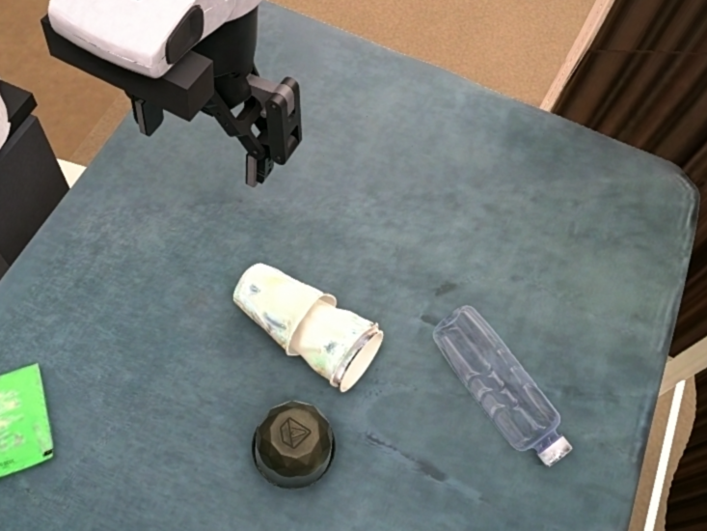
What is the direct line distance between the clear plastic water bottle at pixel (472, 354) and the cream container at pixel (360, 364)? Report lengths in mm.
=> 120
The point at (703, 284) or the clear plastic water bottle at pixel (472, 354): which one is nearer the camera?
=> clear plastic water bottle at pixel (472, 354)
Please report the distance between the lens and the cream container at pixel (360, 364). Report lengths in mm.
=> 777
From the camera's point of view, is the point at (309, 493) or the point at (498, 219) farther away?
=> point at (498, 219)
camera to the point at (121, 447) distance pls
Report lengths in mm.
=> 719
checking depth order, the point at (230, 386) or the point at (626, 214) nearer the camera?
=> point at (230, 386)
